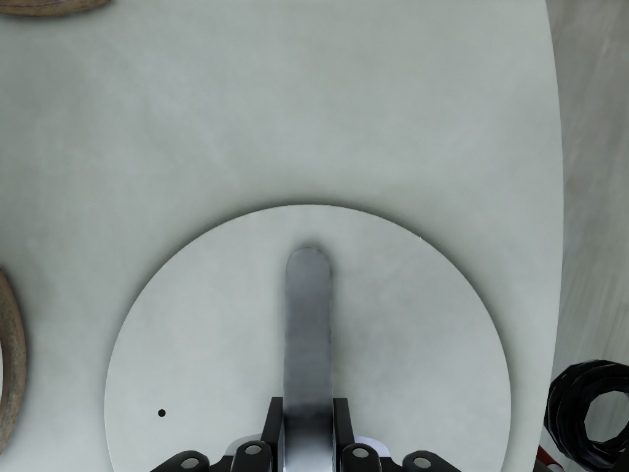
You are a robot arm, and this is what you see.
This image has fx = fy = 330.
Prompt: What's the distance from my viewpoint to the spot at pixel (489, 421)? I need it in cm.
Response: 16.4 cm

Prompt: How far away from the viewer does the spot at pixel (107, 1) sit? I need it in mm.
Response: 170 mm

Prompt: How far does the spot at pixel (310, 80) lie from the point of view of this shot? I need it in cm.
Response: 17.3 cm

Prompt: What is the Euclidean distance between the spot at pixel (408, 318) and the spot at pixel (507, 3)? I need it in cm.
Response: 17.2 cm

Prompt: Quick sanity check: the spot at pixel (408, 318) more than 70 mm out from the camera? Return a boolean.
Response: true

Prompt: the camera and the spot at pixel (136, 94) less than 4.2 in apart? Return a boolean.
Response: false

